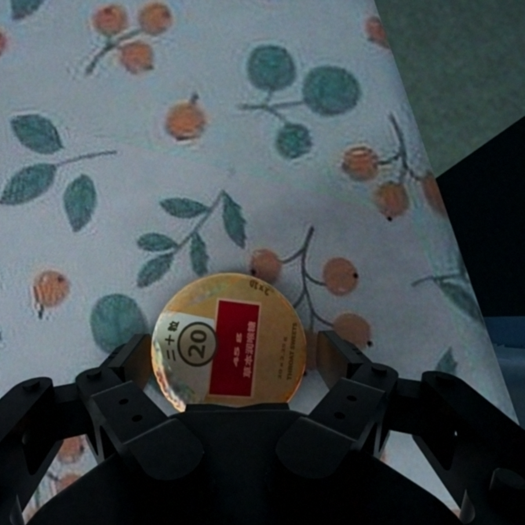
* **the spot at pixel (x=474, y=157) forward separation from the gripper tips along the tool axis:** 0.112 m
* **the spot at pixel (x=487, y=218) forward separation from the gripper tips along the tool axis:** 0.105 m
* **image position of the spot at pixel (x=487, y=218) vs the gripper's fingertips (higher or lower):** higher
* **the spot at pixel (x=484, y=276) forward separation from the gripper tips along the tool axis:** 0.111 m
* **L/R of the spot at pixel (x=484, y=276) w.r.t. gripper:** right
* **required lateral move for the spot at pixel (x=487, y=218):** right
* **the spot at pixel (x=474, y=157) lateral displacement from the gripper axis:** right: 0.197 m
